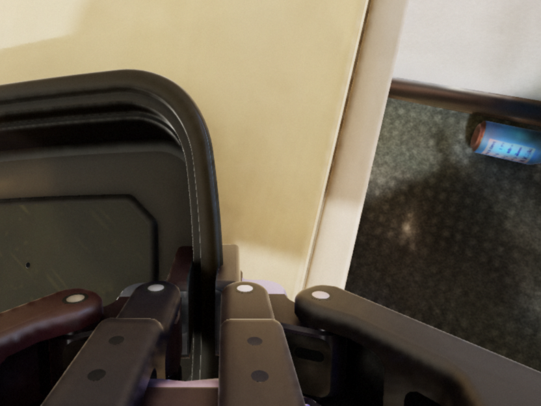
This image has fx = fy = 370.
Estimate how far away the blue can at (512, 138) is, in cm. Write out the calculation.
Actual size ≈ 6.5 cm
Edges: (509, 159), (515, 126)
Apparent size = √((515 − 509)² + (159 − 126)²) = 34 px
Distance from the camera = focal length × actual size ÷ apparent size = 370 × 6.5 ÷ 34 = 70.7 cm
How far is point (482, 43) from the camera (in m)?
0.547
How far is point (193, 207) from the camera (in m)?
0.122
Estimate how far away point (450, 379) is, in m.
0.060
